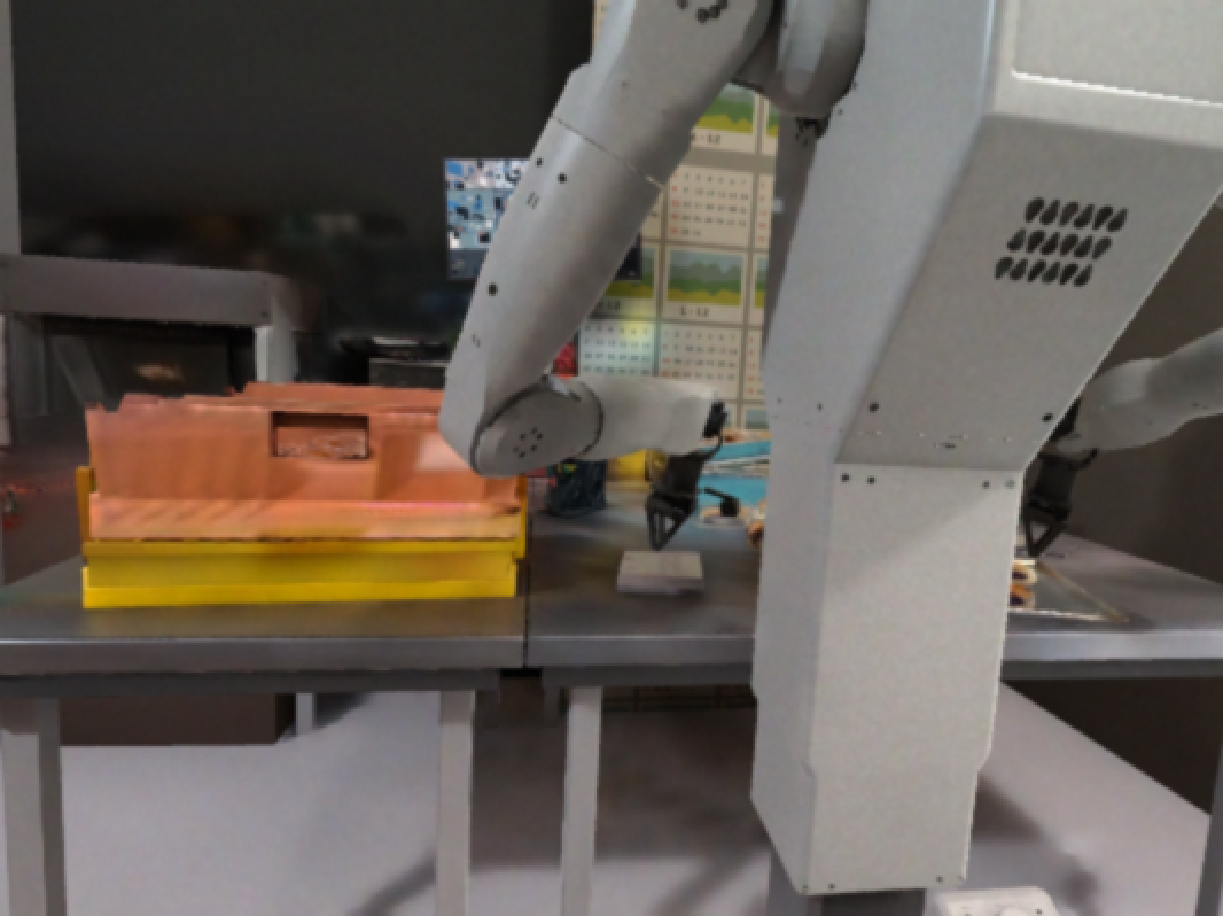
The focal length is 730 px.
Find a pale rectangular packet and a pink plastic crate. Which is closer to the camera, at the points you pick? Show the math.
Pale rectangular packet: pixel (680, 565), depth ≈ 115.8 cm
Pink plastic crate: pixel (159, 467), depth ≈ 86.4 cm
Comparison: 86.4 < 115.8
Closer to the camera: pink plastic crate
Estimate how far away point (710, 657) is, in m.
0.90
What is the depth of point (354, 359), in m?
2.16
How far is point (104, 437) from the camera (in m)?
0.84
